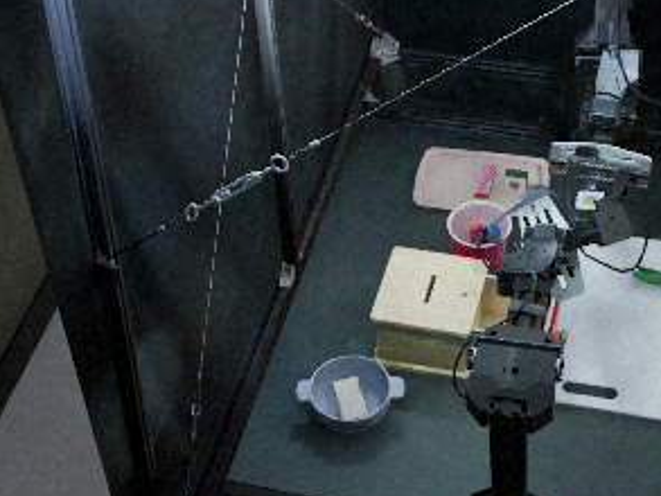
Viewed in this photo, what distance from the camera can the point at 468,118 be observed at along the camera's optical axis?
252.0 cm

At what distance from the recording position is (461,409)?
6.871ft

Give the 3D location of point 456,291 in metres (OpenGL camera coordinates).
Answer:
(0.187, -0.065, -2.108)

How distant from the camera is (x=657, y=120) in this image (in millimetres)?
2518

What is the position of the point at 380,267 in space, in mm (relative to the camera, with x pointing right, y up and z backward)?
(80, -31, -2304)

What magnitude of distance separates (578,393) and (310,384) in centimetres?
39.6

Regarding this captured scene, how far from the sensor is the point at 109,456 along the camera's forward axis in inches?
64.40

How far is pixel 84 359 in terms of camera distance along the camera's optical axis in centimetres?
151.9

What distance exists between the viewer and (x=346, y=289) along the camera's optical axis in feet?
7.46

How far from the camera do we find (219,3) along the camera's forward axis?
1780mm

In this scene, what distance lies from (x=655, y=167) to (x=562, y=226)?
1.870ft

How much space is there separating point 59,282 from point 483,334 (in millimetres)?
471

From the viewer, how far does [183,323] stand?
182.8 centimetres

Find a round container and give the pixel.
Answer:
(323, 382)
